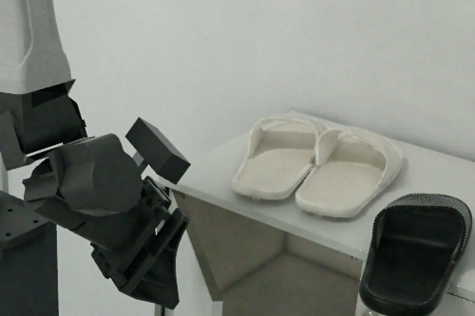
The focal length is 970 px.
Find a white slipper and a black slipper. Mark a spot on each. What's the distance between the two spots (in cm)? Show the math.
White slipper: pixel (291, 158), depth ≈ 128.9 cm
Black slipper: pixel (428, 253), depth ≈ 106.0 cm
Offset across the image ≈ 15.9 cm
Depth offset = 128.9 - 106.0 = 22.9 cm
Total distance = sqrt(offset across the image^2 + depth offset^2) = sqrt(15.9^2 + 22.9^2) = 27.9 cm
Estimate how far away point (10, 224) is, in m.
1.038
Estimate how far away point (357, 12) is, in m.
1.364
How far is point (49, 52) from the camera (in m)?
0.898
